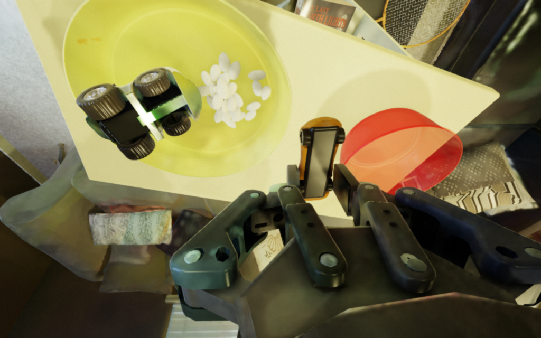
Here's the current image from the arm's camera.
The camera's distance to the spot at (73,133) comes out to 9.8 inches.
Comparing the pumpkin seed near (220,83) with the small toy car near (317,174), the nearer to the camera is the small toy car.
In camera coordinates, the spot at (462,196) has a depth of 52.3 inches.
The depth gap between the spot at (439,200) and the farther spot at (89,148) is 6.2 inches.
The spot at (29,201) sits 53.6 inches from the camera.
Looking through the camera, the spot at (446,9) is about 44.9 inches away.
